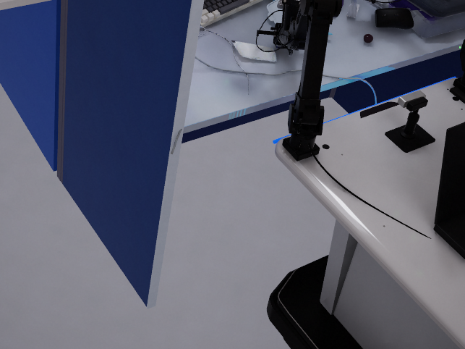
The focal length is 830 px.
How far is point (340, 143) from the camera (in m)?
2.14
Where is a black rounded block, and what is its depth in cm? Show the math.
Pixel: (402, 18)
Edge pixels: (375, 18), (412, 18)
Span in pixels = 412 − 375 = 37 px
True span ≈ 11.3 cm
Depth = focal length × true span / span in pixels = 830 × 11.3 / 37 = 253.5 cm
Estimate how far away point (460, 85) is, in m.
2.34
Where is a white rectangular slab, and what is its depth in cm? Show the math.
Pixel: (244, 48)
Edge pixels: (235, 48), (276, 55)
Span in pixels = √((276 − 235)² + (55 − 48)²) = 42 px
True span ≈ 11.7 cm
Depth = focal length × true span / span in pixels = 830 × 11.7 / 42 = 231.2 cm
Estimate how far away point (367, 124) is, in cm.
220.6
